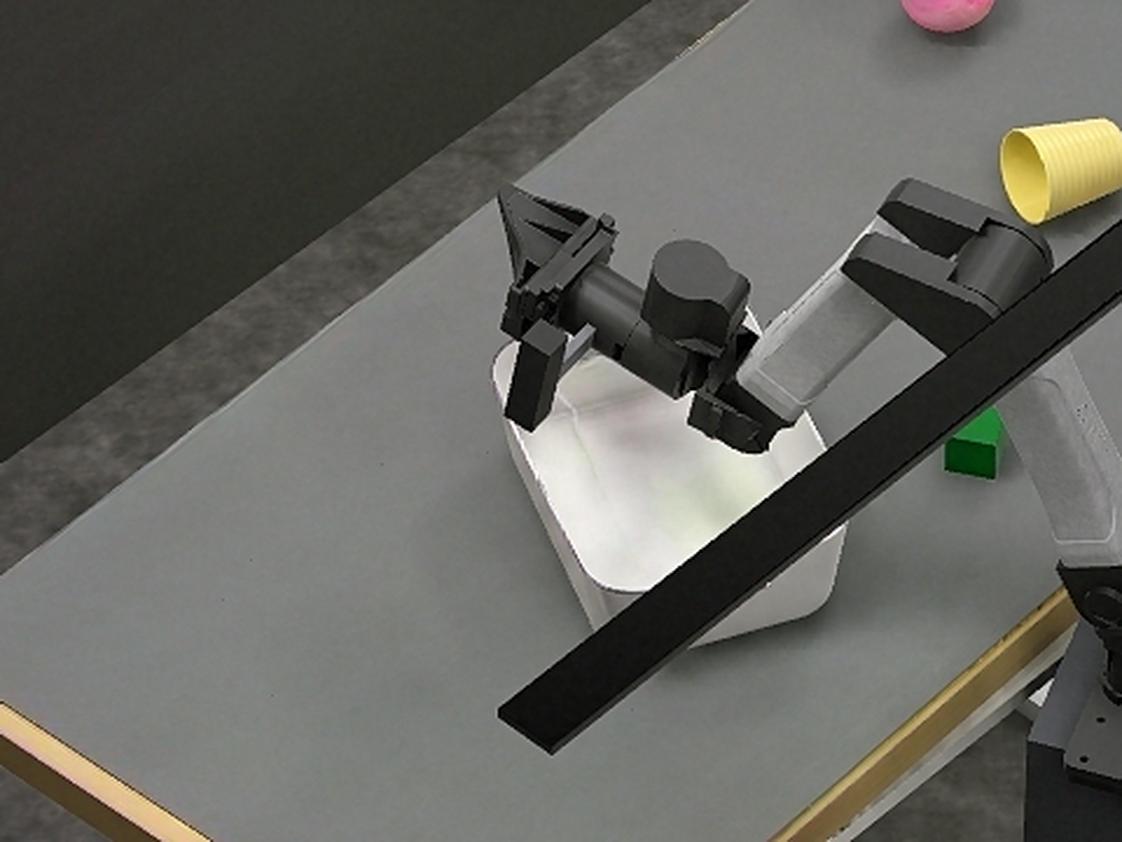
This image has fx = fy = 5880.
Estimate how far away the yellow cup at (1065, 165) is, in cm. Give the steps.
Real size ≈ 6.7 cm
Opposite edges: (1060, 124), (1071, 208)
Apparent size = √((1071 - 1060)² + (208 - 124)²) = 85 px
Depth = focal length × real size / apparent size = 5880 × 6.7 / 85 = 463.5 cm
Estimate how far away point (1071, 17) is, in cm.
483.3
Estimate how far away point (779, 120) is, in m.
4.749
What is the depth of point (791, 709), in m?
4.304
